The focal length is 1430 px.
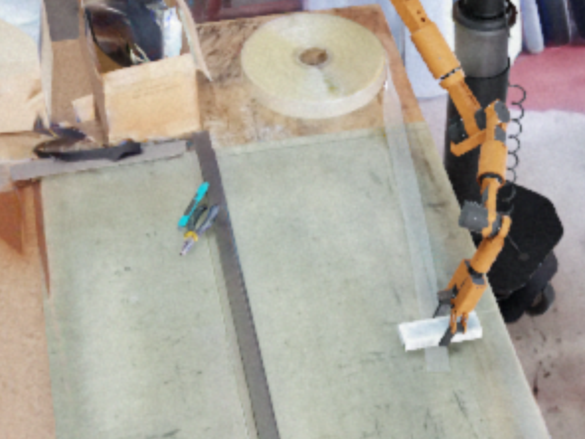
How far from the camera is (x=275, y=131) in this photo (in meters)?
3.79

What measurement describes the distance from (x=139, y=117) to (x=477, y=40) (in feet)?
2.89

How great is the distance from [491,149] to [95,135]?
1.18 meters

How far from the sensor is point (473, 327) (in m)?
3.17

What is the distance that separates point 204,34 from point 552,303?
4.295 feet

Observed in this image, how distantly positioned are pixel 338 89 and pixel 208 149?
1.321 ft

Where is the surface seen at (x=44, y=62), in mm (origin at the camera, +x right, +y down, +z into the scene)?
(-654, -413, 3807)

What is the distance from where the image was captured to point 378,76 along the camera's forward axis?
12.662ft

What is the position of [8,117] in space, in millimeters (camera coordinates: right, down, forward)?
(-739, -264, 3757)

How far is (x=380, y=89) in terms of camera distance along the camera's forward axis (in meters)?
3.90

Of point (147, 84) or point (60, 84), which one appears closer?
point (147, 84)

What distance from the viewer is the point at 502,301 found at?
405.7cm

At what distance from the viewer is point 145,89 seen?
363.8 centimetres

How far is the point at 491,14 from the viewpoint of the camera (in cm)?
352.8

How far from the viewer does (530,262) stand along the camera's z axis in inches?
156.40
